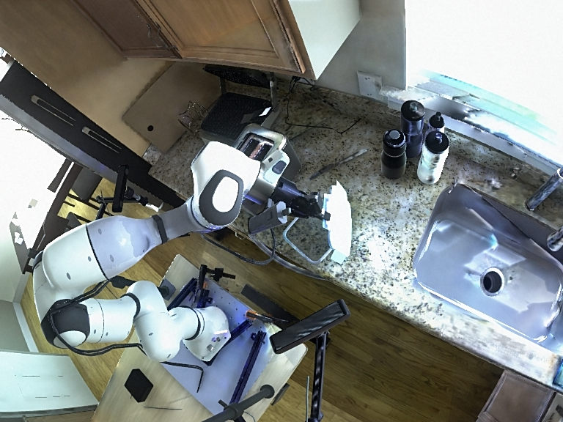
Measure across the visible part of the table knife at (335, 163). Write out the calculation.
Actual size ≈ 23.5 cm
Edges: (309, 177), (365, 148)
Size in the image = √((365 − 309)² + (177 − 148)²) = 63 px
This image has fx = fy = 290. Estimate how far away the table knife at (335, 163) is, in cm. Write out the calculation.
Distance from the camera = focal length × actual size ÷ size in the image = 290 × 23.5 ÷ 63 = 108.2 cm
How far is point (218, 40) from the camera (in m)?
0.595
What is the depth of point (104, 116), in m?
1.024
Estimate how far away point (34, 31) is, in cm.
59.8
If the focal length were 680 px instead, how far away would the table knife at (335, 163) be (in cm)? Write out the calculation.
Distance from the camera = focal length × actual size ÷ size in the image = 680 × 23.5 ÷ 63 = 253.7 cm
